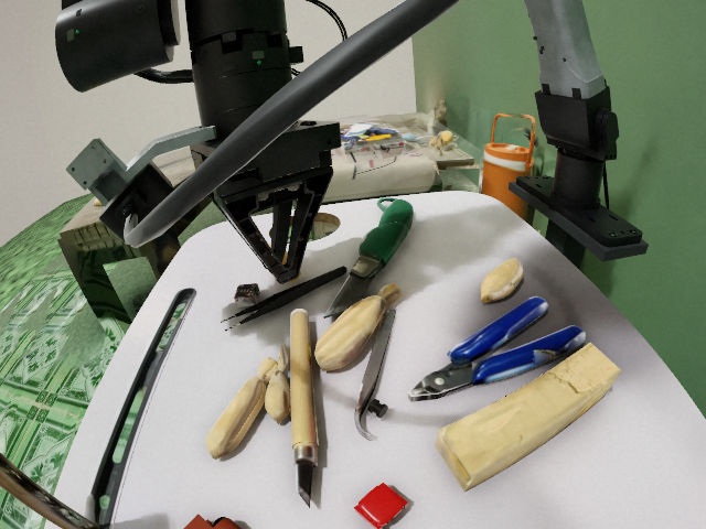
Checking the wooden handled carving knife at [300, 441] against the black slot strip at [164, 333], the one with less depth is the wooden handled carving knife.
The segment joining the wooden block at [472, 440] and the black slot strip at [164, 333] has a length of 21.8 cm.
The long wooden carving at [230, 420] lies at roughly 13.7 cm from the camera.
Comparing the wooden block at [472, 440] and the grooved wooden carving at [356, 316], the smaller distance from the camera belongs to the wooden block.
